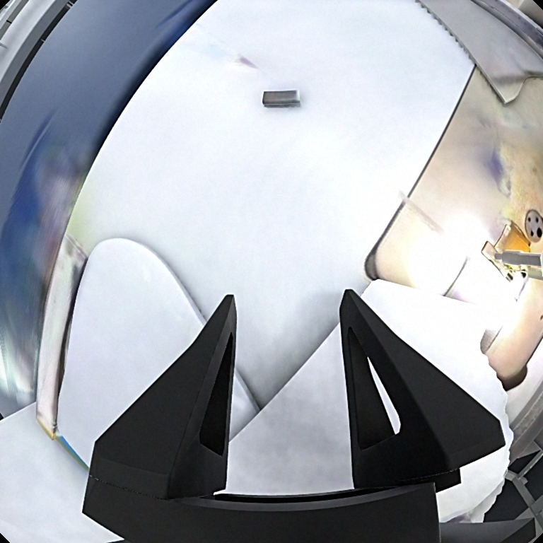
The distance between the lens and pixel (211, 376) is 7 cm.
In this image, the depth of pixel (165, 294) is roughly 17 cm.
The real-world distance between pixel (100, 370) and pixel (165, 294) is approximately 12 cm.
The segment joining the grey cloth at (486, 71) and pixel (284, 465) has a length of 36 cm.
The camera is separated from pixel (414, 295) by 14 cm.
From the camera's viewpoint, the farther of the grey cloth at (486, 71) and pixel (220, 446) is the grey cloth at (486, 71).
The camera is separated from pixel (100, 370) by 19 cm.
